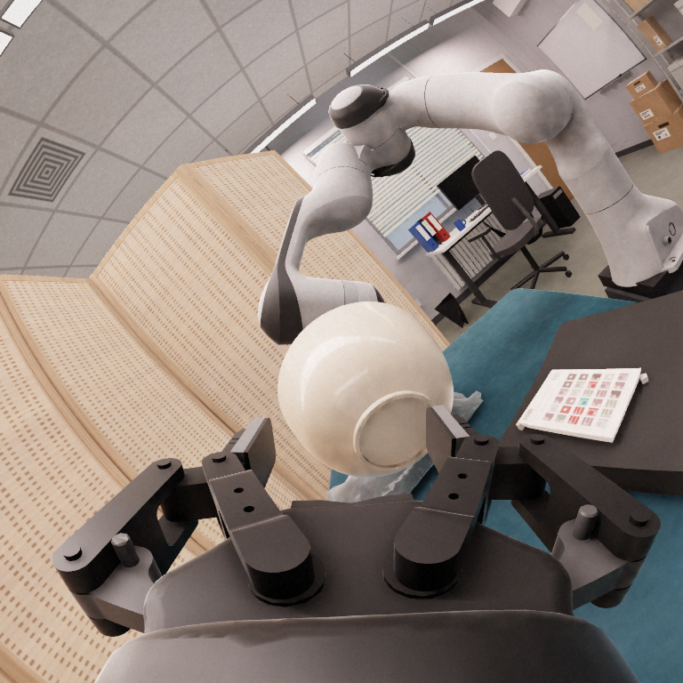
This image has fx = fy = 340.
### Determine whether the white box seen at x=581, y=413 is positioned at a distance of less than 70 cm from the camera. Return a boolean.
True

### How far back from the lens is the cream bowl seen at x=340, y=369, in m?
Around 0.173 m.

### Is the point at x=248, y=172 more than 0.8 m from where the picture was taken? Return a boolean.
True

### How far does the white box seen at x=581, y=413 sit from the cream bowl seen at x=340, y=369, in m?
Around 0.304 m.

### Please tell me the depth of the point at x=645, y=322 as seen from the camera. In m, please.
Around 0.320 m.

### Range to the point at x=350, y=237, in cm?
Around 130.7 cm.

